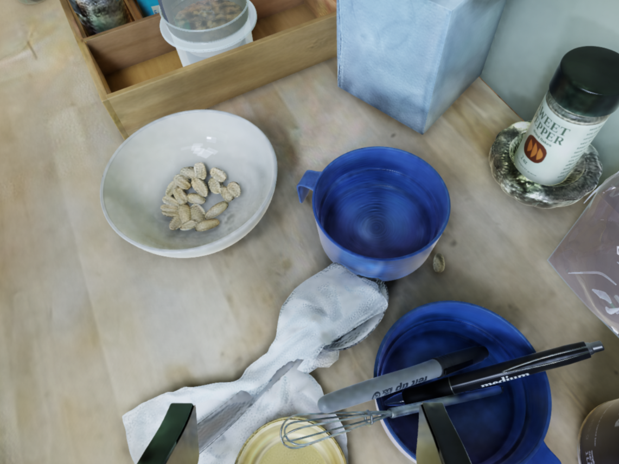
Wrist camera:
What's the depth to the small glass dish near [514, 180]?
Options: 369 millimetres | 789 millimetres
369 millimetres
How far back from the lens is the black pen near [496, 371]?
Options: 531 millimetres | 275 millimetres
275 millimetres
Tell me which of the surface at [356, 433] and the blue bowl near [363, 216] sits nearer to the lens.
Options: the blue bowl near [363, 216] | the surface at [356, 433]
the surface at [356, 433]
